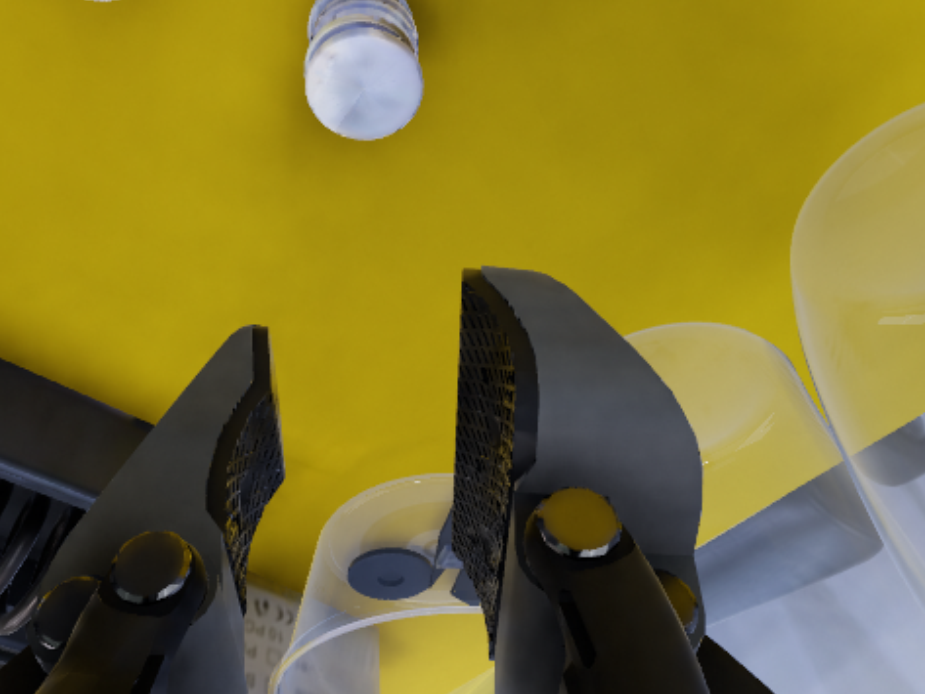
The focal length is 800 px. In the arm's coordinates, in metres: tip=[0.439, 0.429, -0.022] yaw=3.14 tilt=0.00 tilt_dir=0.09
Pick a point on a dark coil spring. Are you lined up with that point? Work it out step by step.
Dark coil spring: pixel (14, 552)
Where the gripper would land: (366, 137)
Offset right in the image ≈ -0.130 m
Offset up in the image ≈ -0.155 m
Image right, in the arm's axes = (cos(yaw), sin(yaw)) = (cos(3.14), sin(3.14)) = (-1.000, 0.002)
Image up, in the arm's axes = (-sin(yaw), cos(yaw)) = (-0.002, -1.000)
Move = offset right × image right + offset up × image up = -0.130 × (-1.000, 0.002) + (-0.155) × (-0.002, -1.000) = (0.130, 0.155) m
New position = tip + move = (0.439, 0.429) + (0.130, 0.155) = (0.569, 0.584) m
Length of the move = √(0.130² + 0.155²) = 0.202 m
Lined up (within 0.02 m)? 0.202 ≥ 0.02, so no
